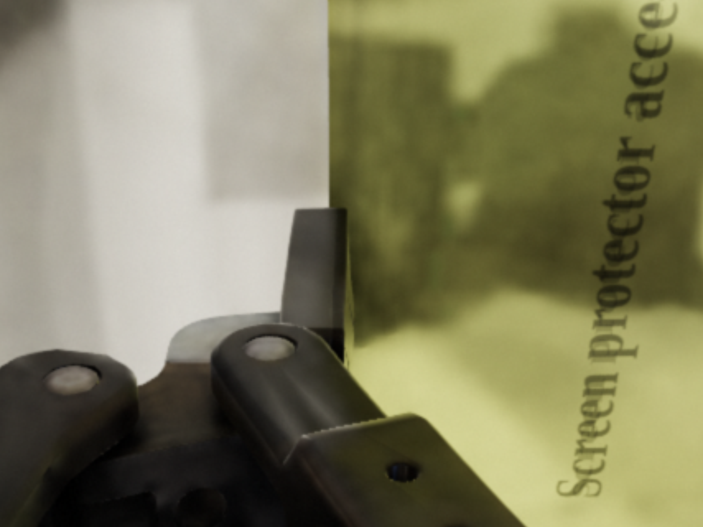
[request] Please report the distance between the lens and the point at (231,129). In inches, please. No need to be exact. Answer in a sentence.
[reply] The camera is 11 inches from the point at (231,129).
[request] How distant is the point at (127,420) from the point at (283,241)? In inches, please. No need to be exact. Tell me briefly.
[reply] Approximately 7 inches.
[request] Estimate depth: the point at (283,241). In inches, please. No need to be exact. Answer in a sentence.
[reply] It's roughly 11 inches from the lens.
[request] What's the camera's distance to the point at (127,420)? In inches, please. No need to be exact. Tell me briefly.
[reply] Looks like 5 inches.
